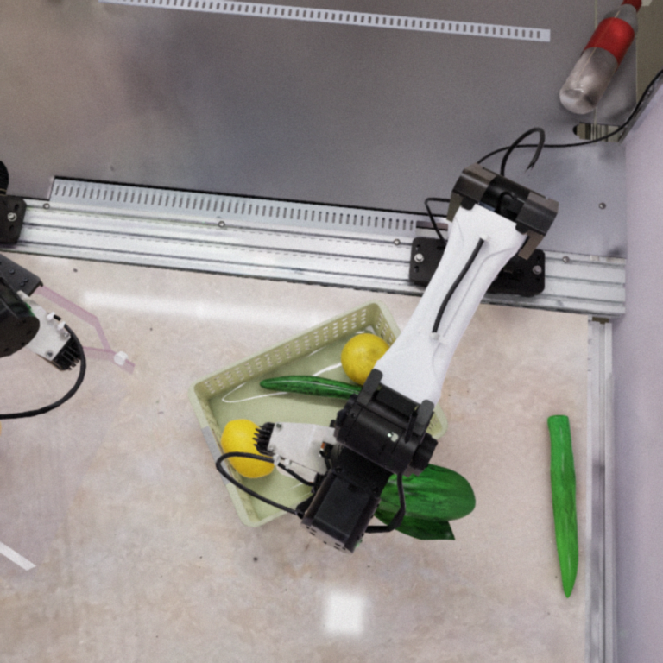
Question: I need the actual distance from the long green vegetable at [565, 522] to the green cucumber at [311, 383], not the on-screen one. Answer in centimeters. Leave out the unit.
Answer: 39.1

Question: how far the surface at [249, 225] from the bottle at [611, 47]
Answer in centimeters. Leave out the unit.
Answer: 63.8

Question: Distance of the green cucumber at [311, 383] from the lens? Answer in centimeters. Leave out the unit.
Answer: 101.2

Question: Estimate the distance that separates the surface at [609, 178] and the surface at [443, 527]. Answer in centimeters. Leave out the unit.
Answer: 63.6

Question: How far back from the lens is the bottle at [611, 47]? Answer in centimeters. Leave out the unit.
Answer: 114.5

